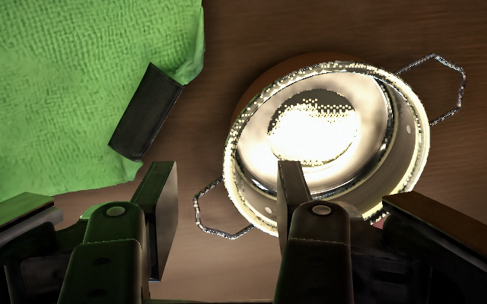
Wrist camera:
The fingertips would come level with the silver pot at [320, 110] after a forward move of 96 millimeters.
Measured sideways from the fingers, the position of the silver pot at [320, 110] is 45 millimeters to the right.
In the gripper's forward direction, the gap from the tips to the spot at pixel [189, 37] measures 74 millimeters.
Aiming the tool tip at the spot at pixel [65, 99] without moving forward requires 77 millimeters to the left and 14 millimeters up.
In the gripper's frame, the silver pot at [320, 110] sits relative to its pointing line, up or down, at 4 millimeters up.
Counting only the direction the gripper points, the spot at pixel [202, 103] is ahead of the jaw tips by 88 millimeters.
To bring the tool in line with the spot at pixel [189, 37], nudge it left.
